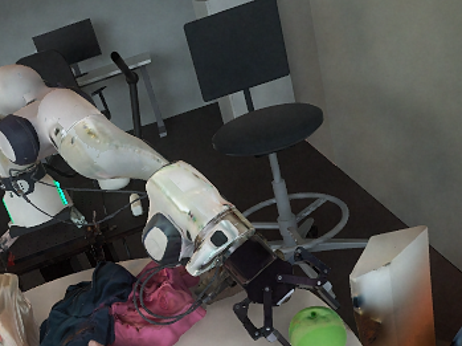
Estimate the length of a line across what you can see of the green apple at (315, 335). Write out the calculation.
Real size: about 7.8 cm
Edge pixels: (288, 335), (346, 335)
Size in the image = 346 - 288 = 58 px
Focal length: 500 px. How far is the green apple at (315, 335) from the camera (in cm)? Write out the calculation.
Depth = focal length * real size / size in the image = 500 * 7.8 / 58 = 67.2 cm
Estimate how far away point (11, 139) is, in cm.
95.8
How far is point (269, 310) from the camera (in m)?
0.728
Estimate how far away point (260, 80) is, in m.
2.085
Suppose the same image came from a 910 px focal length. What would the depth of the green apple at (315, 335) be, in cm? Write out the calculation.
Depth = focal length * real size / size in the image = 910 * 7.8 / 58 = 122.4 cm
